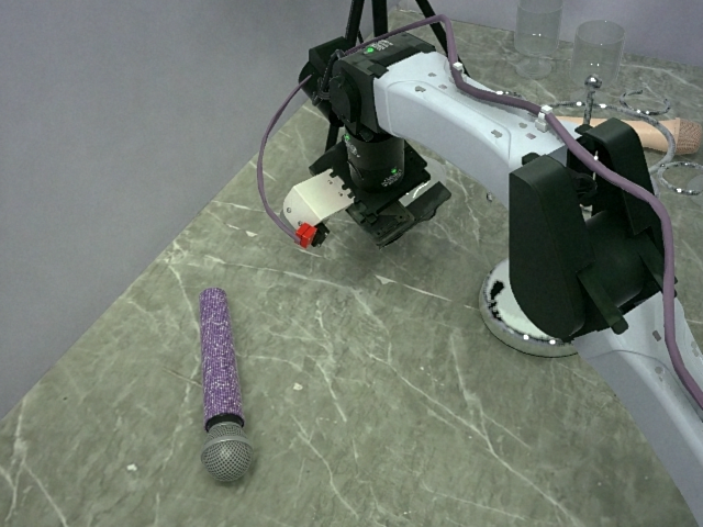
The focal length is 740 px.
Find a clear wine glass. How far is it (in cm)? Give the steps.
Position in the image: (532, 40)
Endpoints: (514, 36), (559, 40)
Apparent span = √((559 − 514)² + (40 − 36)²) = 45 px
Actual span ≈ 6.7 cm
Depth = focal length × actual span ÷ apparent span = 740 × 6.7 ÷ 45 = 110.2 cm
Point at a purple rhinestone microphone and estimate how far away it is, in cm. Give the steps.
Position in the image: (216, 329)
Endpoints: (201, 361), (236, 360)
Apparent span = √((236 − 201)² + (361 − 360)²) = 35 px
Actual span ≈ 3.7 cm
Depth = focal length × actual span ÷ apparent span = 740 × 3.7 ÷ 35 = 78.2 cm
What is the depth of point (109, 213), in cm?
85.3
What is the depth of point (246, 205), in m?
1.004
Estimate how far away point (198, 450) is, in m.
0.748
